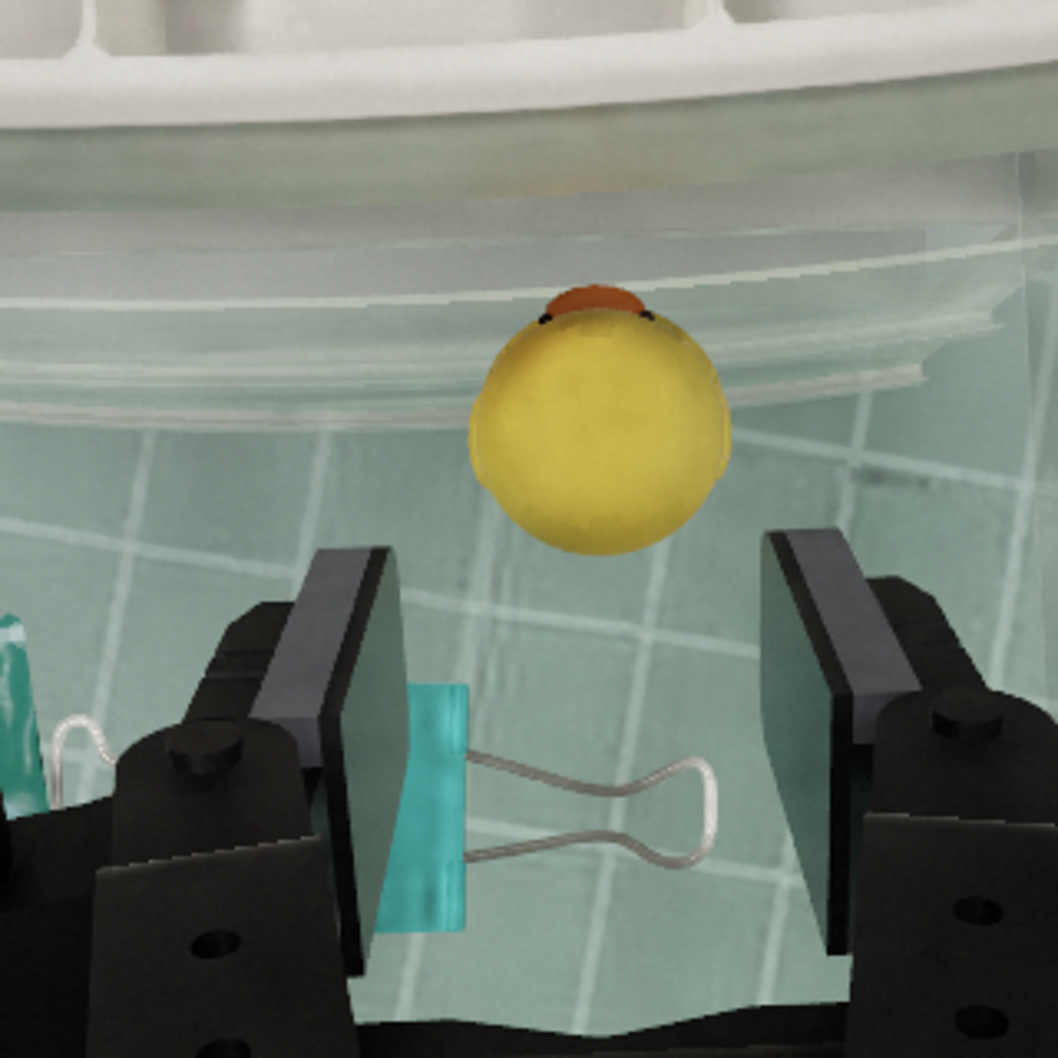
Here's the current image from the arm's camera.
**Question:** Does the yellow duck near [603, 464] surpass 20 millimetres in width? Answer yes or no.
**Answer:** yes

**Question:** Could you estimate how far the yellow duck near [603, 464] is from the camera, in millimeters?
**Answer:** About 214 millimetres.

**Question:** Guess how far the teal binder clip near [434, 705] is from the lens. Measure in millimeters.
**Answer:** It's about 237 millimetres away.

